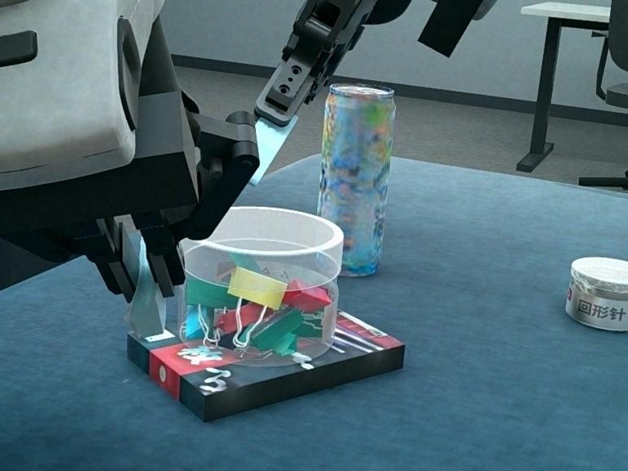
Input: I want to know how far the surface at (9, 131) is from the camera. Use meters. Number only.
Output: 0.264
Input: Could you work out the distance between the surface at (69, 181) and the surface at (185, 177) (meters)? Number only.
Output: 0.034
Input: How far is the surface at (341, 197) to the surface at (315, 52) (meters)? Number only.
Output: 0.219
Input: Say the depth of the surface at (341, 197). Use meters. Number only.
Output: 0.767
Input: From where this photo was taken, how far away is the surface at (315, 52) (meters)? Number only.
Output: 0.563
Input: Camera-to-surface at (69, 181) range (meters)? Number only.
Output: 0.291
